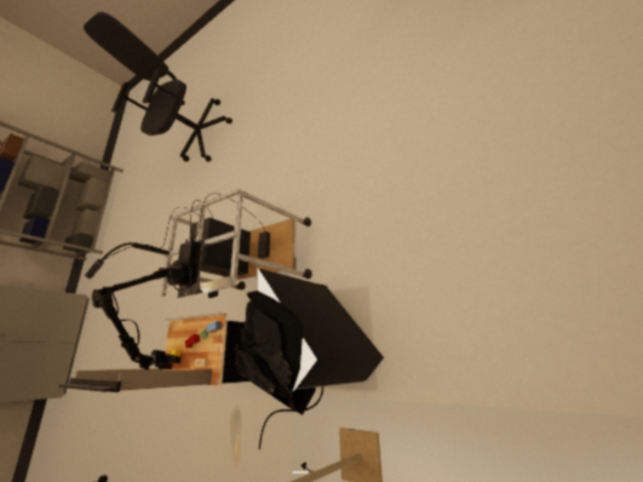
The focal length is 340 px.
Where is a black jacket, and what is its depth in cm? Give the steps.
Pixel: (279, 377)
Opposite edges: (254, 384), (299, 318)
Size in pixels = √((299 − 254)² + (384 − 318)²) = 80 px
Physical size ≈ 26.3 cm
Distance = focal length × physical size / size in pixels = 340 × 26.3 / 80 = 111.8 cm
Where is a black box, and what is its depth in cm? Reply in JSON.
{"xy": [326, 330], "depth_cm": 133.7}
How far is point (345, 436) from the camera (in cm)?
144.7
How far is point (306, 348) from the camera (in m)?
1.143
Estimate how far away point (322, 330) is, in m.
1.316
